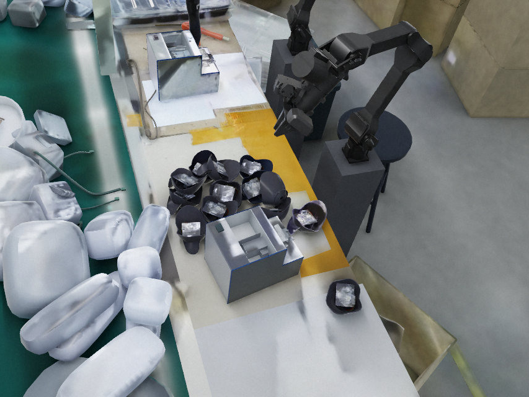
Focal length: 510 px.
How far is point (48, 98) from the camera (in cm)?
147.8
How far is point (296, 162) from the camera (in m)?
1.448
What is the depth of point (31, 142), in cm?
124.3
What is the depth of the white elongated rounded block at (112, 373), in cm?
93.3
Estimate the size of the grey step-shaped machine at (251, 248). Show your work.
Physical size ≈ 20.1 cm
Opposite edges: (208, 267), (289, 233)
Size in pixels = √((289 − 208)² + (267 − 233)²) = 88 px
